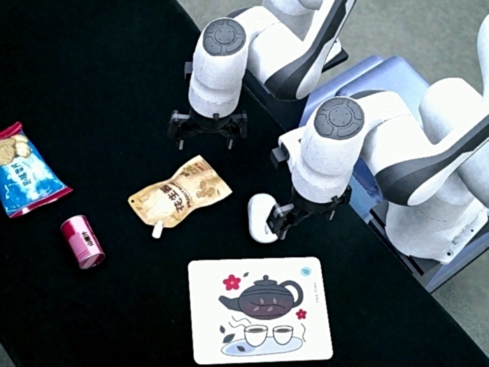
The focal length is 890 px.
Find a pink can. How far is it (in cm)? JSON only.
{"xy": [83, 244], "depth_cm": 166.6}
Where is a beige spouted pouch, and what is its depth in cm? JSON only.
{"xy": [153, 201], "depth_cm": 176.9}
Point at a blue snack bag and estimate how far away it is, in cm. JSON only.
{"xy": [20, 185], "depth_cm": 172.5}
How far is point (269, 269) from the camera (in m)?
1.745
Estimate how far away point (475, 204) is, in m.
1.774
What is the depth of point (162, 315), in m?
1.674
